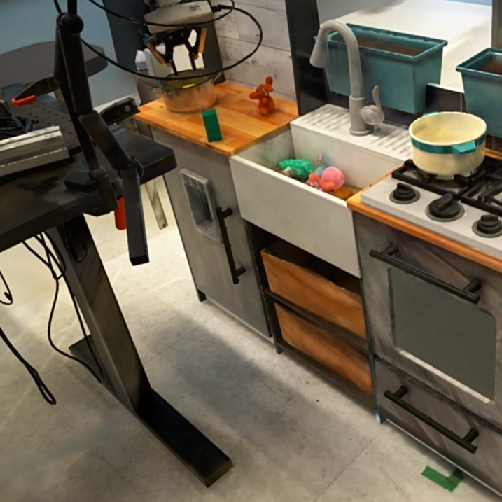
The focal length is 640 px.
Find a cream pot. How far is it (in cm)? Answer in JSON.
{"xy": [454, 151], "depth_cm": 97.8}
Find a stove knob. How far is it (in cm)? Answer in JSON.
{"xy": [449, 206], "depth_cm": 95.8}
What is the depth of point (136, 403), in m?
1.413
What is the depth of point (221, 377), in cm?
154.0
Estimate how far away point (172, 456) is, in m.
1.361
